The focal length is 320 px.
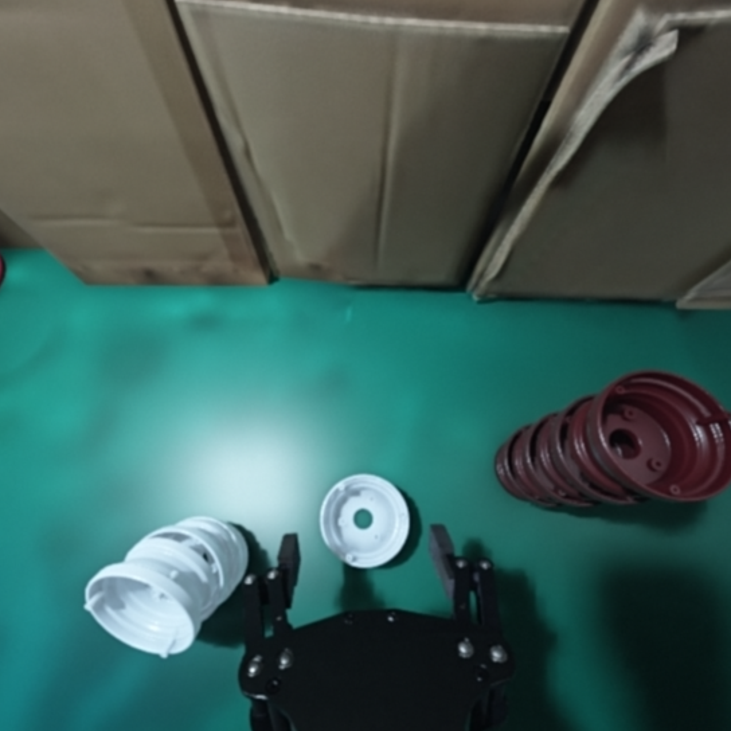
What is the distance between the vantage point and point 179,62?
0.602 ft

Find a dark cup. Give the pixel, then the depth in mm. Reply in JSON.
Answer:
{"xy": [691, 440], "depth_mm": 160}

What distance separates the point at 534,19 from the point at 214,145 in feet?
0.56

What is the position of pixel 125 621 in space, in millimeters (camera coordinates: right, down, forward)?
(-135, 144, 148)

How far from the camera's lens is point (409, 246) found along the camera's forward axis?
27.7cm

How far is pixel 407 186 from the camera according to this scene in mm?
232

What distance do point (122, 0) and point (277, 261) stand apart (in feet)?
0.52

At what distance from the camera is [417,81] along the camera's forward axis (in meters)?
0.18

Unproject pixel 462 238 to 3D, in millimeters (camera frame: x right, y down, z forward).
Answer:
(68, -85, 265)

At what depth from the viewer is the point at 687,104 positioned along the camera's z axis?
195 millimetres

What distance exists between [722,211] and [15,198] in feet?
1.57

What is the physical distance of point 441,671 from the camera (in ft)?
0.29

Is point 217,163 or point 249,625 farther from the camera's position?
point 217,163

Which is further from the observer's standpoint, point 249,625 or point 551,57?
point 551,57

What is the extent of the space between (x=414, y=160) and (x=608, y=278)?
0.20 m

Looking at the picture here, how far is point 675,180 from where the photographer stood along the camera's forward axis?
22.9 centimetres

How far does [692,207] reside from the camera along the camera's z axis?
0.24 m
